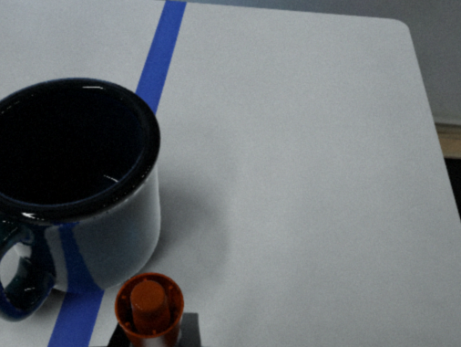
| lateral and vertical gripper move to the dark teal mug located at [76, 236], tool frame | Left: 0.05 m, up: 0.03 m. |
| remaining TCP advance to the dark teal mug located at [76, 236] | 0.06 m. |
